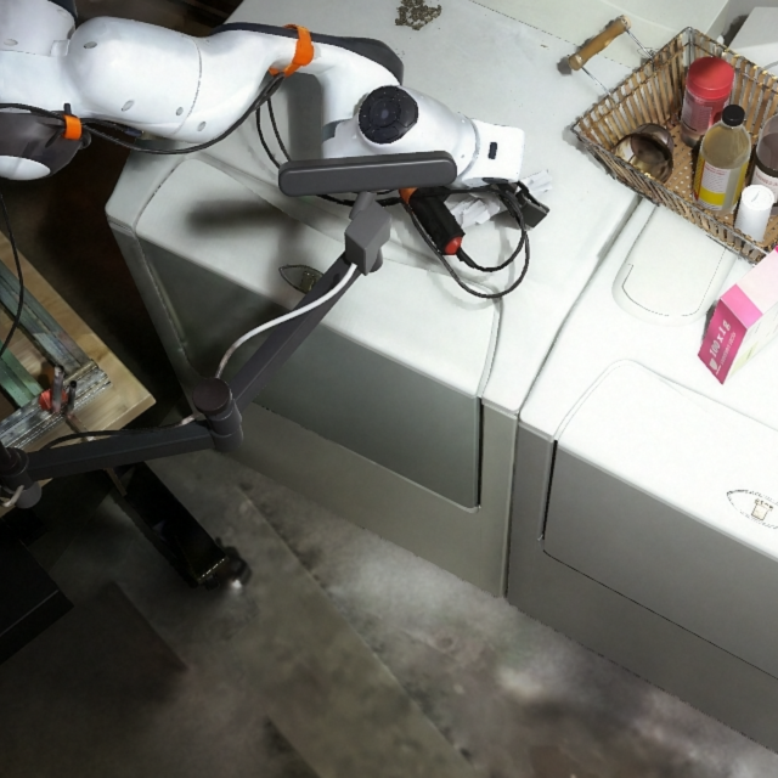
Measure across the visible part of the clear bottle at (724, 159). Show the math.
True span ≈ 6.4 cm
Edges: (699, 153), (747, 165)
Apparent span = √((747 - 699)² + (165 - 153)²) = 49 px
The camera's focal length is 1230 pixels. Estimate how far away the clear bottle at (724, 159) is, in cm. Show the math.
Distance = focal length × true span / apparent span = 1230 × 6.4 / 49 = 160.7 cm
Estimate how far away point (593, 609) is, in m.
2.125
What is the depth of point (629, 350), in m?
1.609
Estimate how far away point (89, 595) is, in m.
2.369
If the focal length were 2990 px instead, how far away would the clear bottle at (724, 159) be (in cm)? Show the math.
Distance = focal length × true span / apparent span = 2990 × 6.4 / 49 = 390.5 cm
